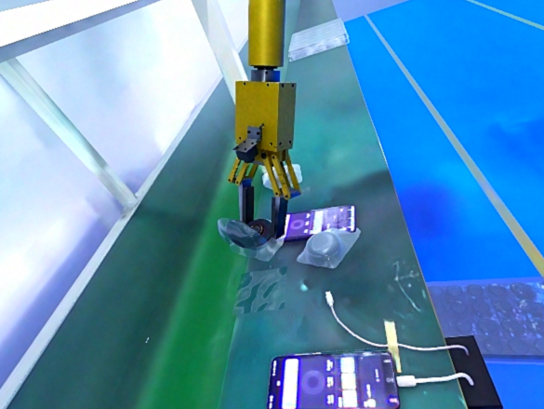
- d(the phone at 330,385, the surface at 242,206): 29 cm
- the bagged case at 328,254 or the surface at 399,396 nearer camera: The surface at 399,396
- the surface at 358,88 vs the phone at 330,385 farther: The surface at 358,88
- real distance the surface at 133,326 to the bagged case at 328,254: 37 cm
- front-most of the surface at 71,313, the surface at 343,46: The surface at 71,313
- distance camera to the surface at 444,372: 40 cm
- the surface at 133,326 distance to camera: 61 cm
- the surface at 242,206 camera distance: 58 cm
